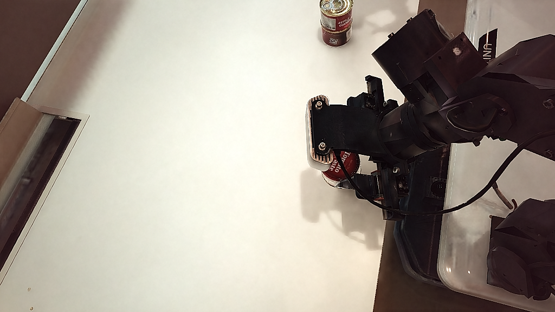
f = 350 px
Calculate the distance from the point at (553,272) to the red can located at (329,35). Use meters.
0.451

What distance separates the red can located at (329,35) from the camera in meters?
0.602

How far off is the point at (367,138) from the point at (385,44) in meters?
0.098

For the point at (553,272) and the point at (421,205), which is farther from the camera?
point at (421,205)

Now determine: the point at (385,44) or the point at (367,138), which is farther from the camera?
point at (367,138)

